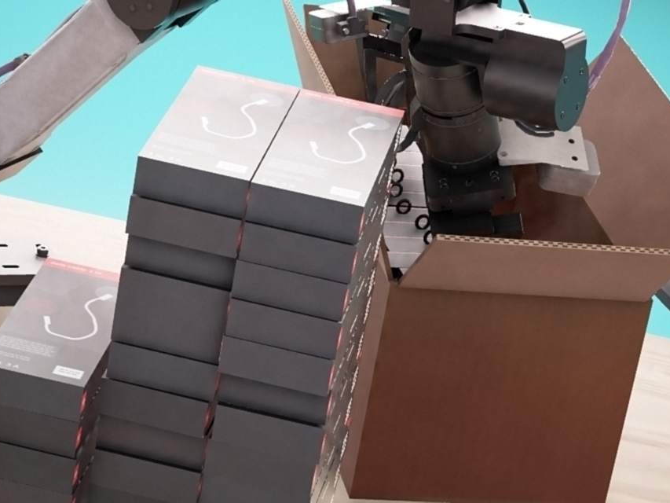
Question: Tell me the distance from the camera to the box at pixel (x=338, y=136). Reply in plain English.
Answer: The depth of the box at pixel (x=338, y=136) is 1.85 m.

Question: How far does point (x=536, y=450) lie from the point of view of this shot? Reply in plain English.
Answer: From the viewpoint of this photo, point (x=536, y=450) is 2.13 m away.

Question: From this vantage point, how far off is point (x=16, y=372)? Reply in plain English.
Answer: The camera is separated from point (x=16, y=372) by 1.82 m.

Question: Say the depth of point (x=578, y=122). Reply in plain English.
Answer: The distance from the camera to point (x=578, y=122) is 2.34 m.

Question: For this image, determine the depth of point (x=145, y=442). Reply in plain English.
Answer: From the viewpoint of this photo, point (x=145, y=442) is 1.85 m away.

